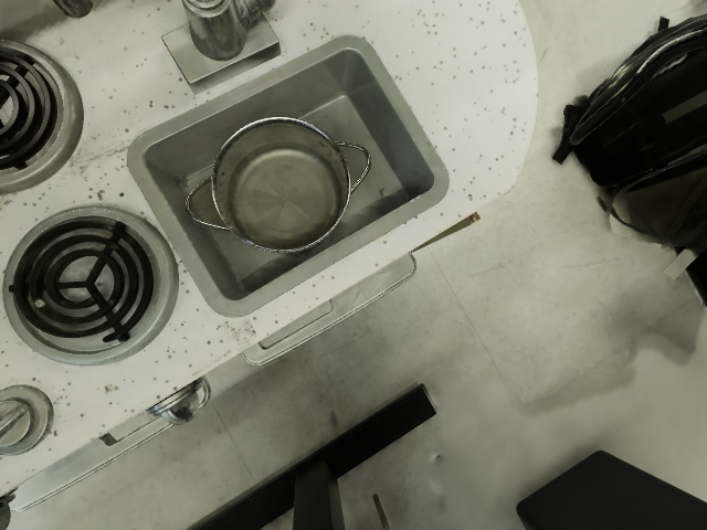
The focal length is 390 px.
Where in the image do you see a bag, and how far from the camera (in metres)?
(651,208), 0.853 metres

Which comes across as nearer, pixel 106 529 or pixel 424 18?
pixel 424 18

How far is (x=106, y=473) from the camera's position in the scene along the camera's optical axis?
32.77 inches

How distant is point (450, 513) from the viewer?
0.904 metres

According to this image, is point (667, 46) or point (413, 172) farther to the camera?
point (667, 46)

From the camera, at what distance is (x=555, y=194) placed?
1009 mm

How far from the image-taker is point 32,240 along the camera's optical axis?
0.321 meters

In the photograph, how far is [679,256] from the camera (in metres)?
0.821

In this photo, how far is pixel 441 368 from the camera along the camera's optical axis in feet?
3.063

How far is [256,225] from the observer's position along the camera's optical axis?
41.8 cm

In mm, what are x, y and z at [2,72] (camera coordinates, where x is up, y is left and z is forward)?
(161, 294, 329)

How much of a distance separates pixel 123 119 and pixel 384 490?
0.886 metres

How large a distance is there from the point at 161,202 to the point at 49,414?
19.4 cm

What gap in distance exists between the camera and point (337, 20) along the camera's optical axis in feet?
1.251

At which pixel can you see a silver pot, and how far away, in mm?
[263,198], 422 mm

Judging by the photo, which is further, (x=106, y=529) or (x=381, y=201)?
(x=106, y=529)

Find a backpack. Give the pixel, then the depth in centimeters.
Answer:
(622, 131), 90.9 centimeters

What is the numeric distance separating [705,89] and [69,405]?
3.782 ft

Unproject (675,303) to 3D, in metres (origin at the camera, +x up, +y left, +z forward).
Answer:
(-0.099, -0.836, 1.018)

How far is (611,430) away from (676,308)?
14.18 inches
